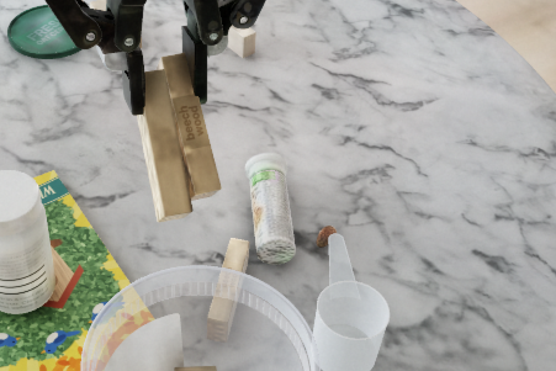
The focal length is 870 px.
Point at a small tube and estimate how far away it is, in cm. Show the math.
Location: (270, 220)
Endpoints: (254, 219), (290, 215)
Size in the image = √((290 - 254)² + (219 - 215)²) = 36 px
True size ≈ 2.8 cm
Distance from the camera = focal length × true size / size in the image = 870 × 2.8 / 36 = 67.7 cm
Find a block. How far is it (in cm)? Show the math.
Location: (194, 120)
Endpoints: (169, 55), (208, 197)
Size in the image = √((208 - 169)² + (197 - 55)²) = 147 px
True size ≈ 7.6 cm
Distance from the camera = focal length × true size / size in the image = 870 × 7.6 / 147 = 45.0 cm
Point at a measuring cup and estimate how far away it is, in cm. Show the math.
Location: (347, 305)
Endpoints: (317, 301), (389, 315)
Size in the image = √((389 - 317)² + (315 - 301)²) = 73 px
True size ≈ 4.7 cm
Distance from the camera = focal length × true size / size in the image = 870 × 4.7 / 73 = 56.0 cm
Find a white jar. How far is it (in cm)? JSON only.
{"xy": [17, 280], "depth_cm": 57.1}
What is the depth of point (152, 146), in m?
0.435
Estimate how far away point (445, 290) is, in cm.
62.9
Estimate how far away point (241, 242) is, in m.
0.627
